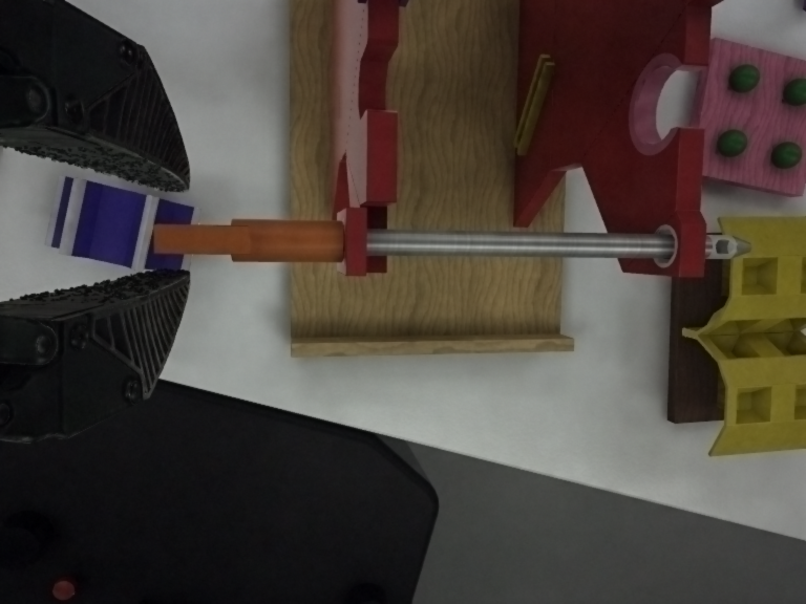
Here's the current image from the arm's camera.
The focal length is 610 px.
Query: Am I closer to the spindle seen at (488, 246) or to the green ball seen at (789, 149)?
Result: The fingertips lie closer to one of the spindle seen at (488, 246) and the green ball seen at (789, 149): the spindle.
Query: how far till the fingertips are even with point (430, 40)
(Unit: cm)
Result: In the pointing direction, the distance still to close between the jaws and point (430, 40) is 18.2cm.
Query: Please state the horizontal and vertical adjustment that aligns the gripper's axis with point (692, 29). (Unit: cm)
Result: Aligning the claw with point (692, 29) in the tool frame takes 17.3cm to the right and 7.0cm up.
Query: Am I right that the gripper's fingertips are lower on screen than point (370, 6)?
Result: Yes.
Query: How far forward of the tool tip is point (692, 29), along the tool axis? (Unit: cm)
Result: The gripper's remaining advance to be level with point (692, 29) is 4.0cm.
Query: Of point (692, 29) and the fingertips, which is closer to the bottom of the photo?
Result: The fingertips are nearer the bottom of the photo than point (692, 29).
